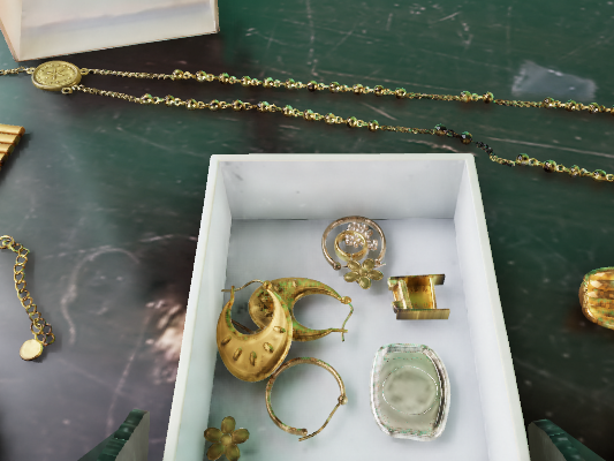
viewer distance to the gold rosary necklace @ (40,78) (mm):
224
measured depth of the small gold clasp @ (422,303) (mm):
165
estimated depth of the gold crescent earring @ (275,344) (mm):
153
pixel (309,405) z distance from camera (mm):
152
